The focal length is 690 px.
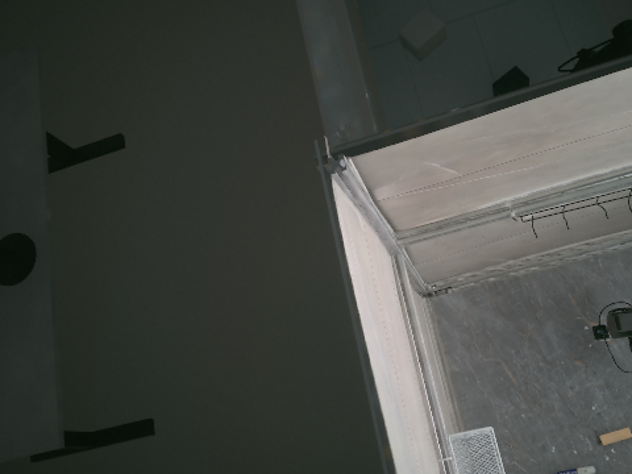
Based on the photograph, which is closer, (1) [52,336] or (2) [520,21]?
(2) [520,21]

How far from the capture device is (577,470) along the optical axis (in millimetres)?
1756

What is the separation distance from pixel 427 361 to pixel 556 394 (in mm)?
518

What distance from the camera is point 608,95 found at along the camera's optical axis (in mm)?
1161

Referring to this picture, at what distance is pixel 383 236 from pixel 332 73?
368mm

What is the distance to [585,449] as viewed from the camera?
5.843ft

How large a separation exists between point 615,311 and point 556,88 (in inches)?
26.76

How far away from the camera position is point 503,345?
6.275 ft

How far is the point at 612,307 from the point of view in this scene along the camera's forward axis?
6.099ft

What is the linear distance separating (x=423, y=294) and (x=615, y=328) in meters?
0.594

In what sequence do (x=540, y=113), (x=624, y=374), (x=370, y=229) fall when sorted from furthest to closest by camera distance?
(x=624, y=374), (x=370, y=229), (x=540, y=113)

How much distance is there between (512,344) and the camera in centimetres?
190.6

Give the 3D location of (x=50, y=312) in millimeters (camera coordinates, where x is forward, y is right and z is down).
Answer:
(2409, -926, 265)

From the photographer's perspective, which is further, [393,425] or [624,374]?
[624,374]

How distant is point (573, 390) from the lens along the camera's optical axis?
1.829 metres

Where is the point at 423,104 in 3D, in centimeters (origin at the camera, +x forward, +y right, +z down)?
(219.1, 34.1, -42.0)

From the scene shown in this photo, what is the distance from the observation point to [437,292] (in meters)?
2.014
